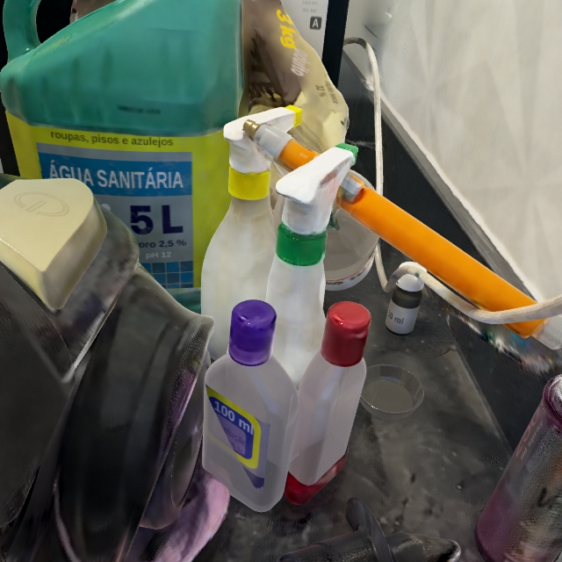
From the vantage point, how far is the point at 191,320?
0.34 metres

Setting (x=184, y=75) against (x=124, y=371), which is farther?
(x=184, y=75)

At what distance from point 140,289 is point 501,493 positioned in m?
0.26

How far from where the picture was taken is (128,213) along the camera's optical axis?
456 millimetres

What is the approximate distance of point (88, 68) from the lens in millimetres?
403

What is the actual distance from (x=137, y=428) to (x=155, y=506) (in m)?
0.07

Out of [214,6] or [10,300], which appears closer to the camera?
[10,300]

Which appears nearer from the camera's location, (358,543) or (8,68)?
(358,543)

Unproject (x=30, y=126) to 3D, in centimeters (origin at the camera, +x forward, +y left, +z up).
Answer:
(42.3, 19.4, 11.9)

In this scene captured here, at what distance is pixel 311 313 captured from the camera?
0.36 m

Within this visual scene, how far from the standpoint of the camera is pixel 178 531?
354 millimetres

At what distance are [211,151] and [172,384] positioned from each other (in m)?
0.22

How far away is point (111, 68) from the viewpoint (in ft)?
1.32

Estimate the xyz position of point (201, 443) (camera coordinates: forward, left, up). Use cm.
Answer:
(40.0, 5.8, -11.9)

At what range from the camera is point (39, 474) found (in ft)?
0.71

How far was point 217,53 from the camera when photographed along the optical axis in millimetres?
417
